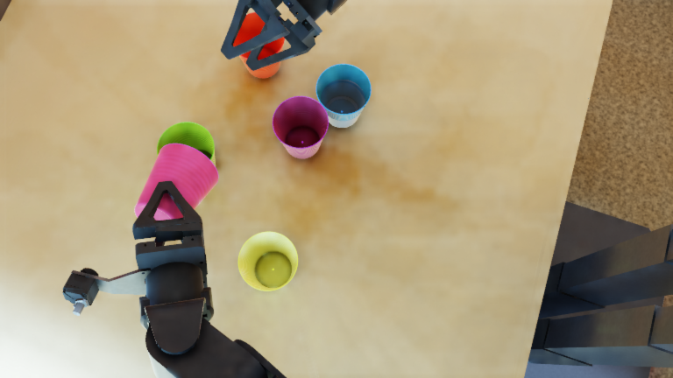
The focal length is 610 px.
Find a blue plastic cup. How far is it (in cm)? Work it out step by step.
Location: (342, 91)
Edge pixels: (332, 65), (357, 118)
Apparent size = √((357 - 332)² + (118 - 65)²) = 59 px
Physical size ≈ 8.5 cm
Depth = focal length × physical size / apparent size = 610 × 8.5 / 59 = 87.9 cm
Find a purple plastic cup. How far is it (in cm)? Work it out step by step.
Location: (293, 114)
Edge pixels: (286, 150), (312, 98)
Apparent size = √((312 - 286)² + (150 - 98)²) = 58 px
Physical size ≈ 8.5 cm
Depth = focal length × physical size / apparent size = 610 × 8.5 / 58 = 89.4 cm
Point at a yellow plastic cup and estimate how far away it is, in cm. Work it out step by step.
Location: (263, 270)
Edge pixels: (268, 231), (268, 291)
Apparent size = 291 - 231 = 60 px
Physical size ≈ 8.3 cm
Depth = focal length × physical size / apparent size = 610 × 8.3 / 60 = 84.4 cm
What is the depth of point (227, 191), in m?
0.88
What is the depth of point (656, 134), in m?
1.69
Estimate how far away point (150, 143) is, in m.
0.90
